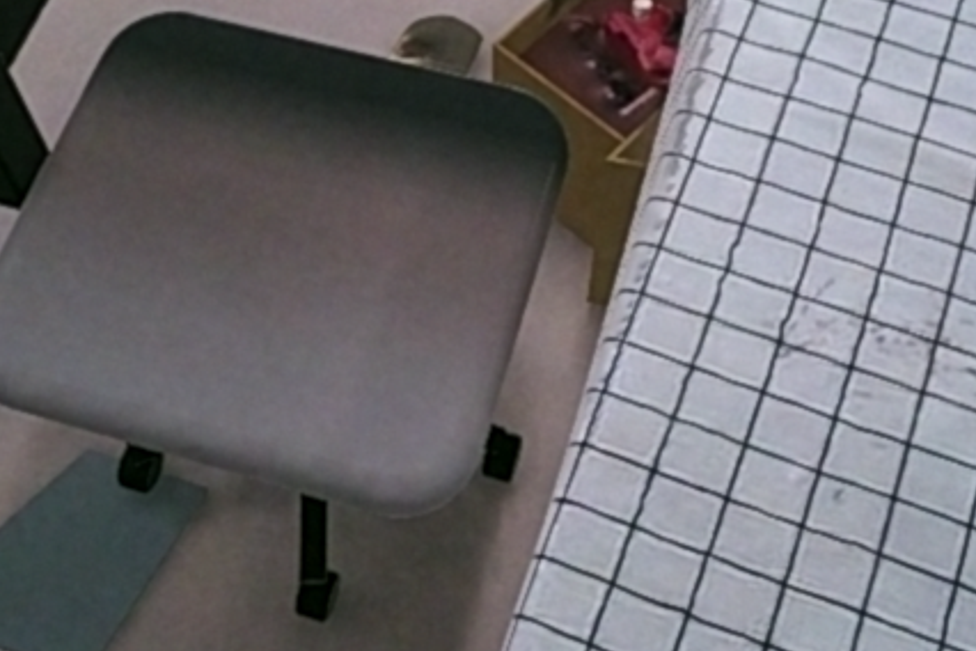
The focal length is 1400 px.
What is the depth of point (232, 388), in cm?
117.3
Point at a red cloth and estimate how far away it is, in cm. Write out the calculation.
Location: (644, 37)
Opposite edges: (636, 16), (646, 86)
Apparent size = √((646 − 636)² + (86 − 16)²) = 71 px
Actual size ≈ 8.0 cm
Distance = focal length × actual size ÷ apparent size = 1400 × 8.0 ÷ 71 = 157.7 cm
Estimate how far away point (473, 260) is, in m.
1.23
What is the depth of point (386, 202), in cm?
126.1
